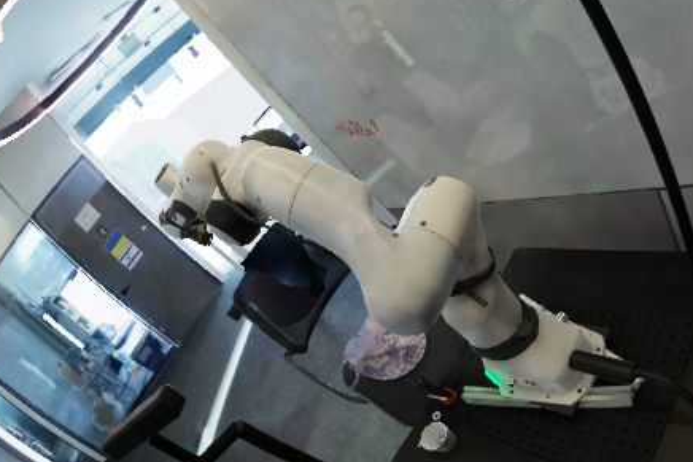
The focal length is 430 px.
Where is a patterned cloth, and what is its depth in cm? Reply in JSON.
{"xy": [396, 359], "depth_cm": 113.6}
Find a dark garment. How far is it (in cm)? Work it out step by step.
Position in the image: (280, 259)
Opposite edges: (252, 248), (325, 276)
Size in pixels = √((325 - 252)² + (276 - 248)²) = 78 px
True size ≈ 24.4 cm
Depth = focal length · true size / size in pixels = 430 · 24.4 / 78 = 134.5 cm
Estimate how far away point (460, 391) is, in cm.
80.6
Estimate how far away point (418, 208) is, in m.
0.60
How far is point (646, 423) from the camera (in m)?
0.52
